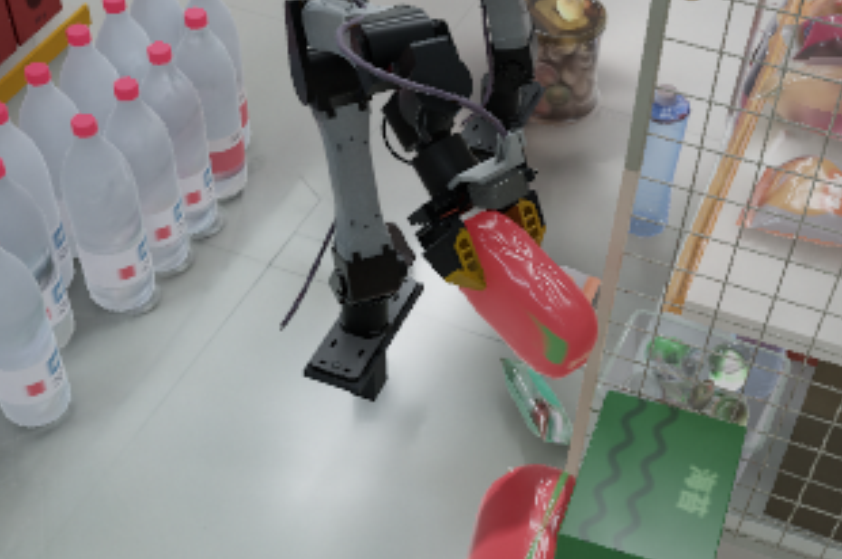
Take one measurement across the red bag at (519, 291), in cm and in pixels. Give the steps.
Real span ≈ 15.7 cm
Opposite edges: (472, 242), (586, 361)
Span in the image = √((586 − 472)² + (361 − 242)²) = 165 px
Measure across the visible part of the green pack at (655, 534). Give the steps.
Real span ≈ 15.1 cm
Opposite edges: (568, 509), (716, 553)
Span in the image = √((716 − 568)² + (553 − 509)²) = 154 px
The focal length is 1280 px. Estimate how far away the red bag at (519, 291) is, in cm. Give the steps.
Depth = focal length × real span / span in the image = 1280 × 15.7 / 165 = 121.8 cm
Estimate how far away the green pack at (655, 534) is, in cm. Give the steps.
Depth = focal length × real span / span in the image = 1280 × 15.1 / 154 = 125.5 cm
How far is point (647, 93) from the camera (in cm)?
111.0
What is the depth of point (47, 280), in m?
1.730
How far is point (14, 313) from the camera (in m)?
1.572
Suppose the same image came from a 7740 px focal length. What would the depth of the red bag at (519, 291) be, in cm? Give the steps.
Depth = focal length × real span / span in the image = 7740 × 15.7 / 165 = 736.5 cm
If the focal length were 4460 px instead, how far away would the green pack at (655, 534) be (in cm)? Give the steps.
Depth = focal length × real span / span in the image = 4460 × 15.1 / 154 = 437.3 cm
